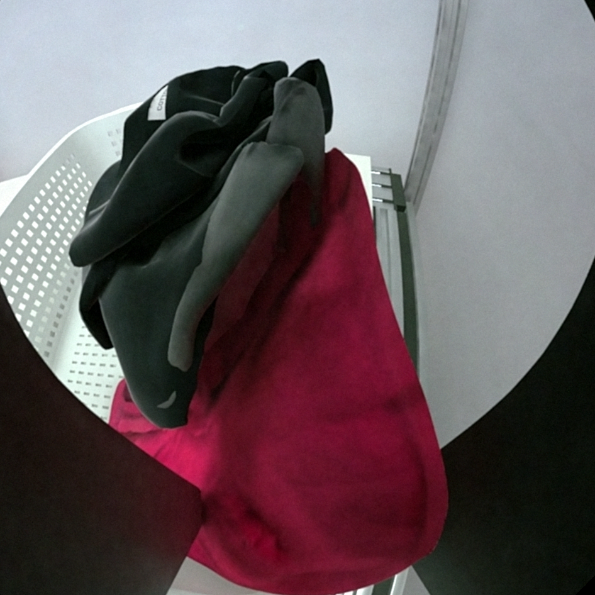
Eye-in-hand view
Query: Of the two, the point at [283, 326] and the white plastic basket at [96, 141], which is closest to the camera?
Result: the point at [283, 326]
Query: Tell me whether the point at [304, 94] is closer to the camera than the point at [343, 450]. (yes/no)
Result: no
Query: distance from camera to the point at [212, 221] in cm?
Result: ~7.9 cm
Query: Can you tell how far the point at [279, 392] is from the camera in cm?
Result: ~6.9 cm
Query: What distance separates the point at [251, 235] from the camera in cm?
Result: ~6.3 cm
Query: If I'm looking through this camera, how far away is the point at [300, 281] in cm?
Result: ~8.9 cm
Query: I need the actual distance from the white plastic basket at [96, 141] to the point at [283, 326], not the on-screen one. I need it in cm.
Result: ~32.2 cm
